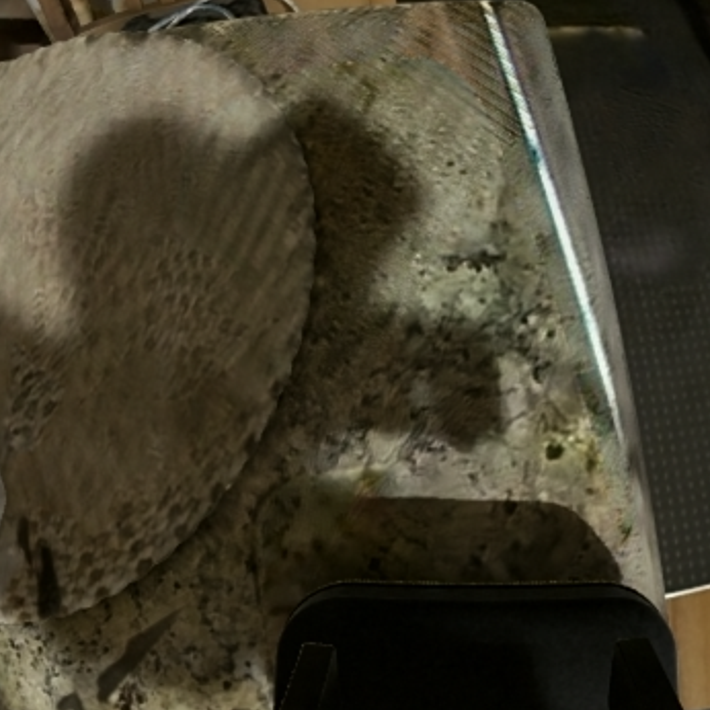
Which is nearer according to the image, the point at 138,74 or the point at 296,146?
the point at 296,146

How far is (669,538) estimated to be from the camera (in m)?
1.083

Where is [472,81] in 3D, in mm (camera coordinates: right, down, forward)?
(65, -156, 320)

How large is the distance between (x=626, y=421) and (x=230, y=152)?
0.243 meters

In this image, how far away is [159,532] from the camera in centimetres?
25.4

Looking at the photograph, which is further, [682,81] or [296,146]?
[682,81]

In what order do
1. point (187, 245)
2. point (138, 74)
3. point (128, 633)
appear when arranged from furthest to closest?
point (138, 74) > point (187, 245) > point (128, 633)

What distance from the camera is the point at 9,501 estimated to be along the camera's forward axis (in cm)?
26.7

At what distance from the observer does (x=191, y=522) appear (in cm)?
25.4

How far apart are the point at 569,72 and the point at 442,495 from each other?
1606 millimetres

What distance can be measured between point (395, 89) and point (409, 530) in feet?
0.776

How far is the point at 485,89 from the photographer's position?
0.317 metres

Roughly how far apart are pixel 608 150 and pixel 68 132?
139.4cm

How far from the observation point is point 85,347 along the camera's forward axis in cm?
28.8

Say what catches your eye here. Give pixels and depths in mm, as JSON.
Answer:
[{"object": "round woven placemat", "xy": [103, 161], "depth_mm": 329}]

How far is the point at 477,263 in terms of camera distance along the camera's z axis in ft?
0.922

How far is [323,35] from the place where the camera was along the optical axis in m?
0.348

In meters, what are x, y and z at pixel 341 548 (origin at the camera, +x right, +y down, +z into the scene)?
(-0.007, 0.081, 0.247)
